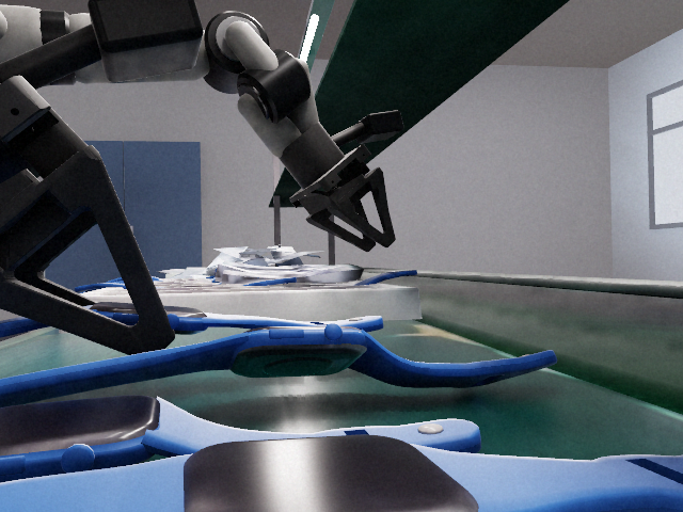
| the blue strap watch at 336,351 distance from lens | 19.0 cm. |
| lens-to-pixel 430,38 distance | 99.2 cm. |
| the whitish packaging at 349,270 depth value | 66.1 cm. |
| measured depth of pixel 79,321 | 19.6 cm. |
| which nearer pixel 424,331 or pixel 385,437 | Pixel 385,437. |
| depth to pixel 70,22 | 46.9 cm. |
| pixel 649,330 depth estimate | 41.6 cm. |
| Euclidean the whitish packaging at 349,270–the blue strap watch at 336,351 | 47.1 cm. |
